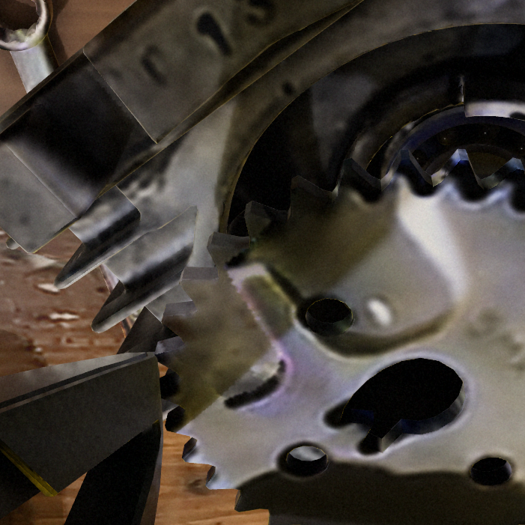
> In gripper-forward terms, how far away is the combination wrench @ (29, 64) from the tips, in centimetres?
About 13.3 centimetres.
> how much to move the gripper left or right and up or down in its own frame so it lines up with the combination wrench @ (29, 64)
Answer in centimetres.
Left 9.7 centimetres, up 3.3 centimetres.
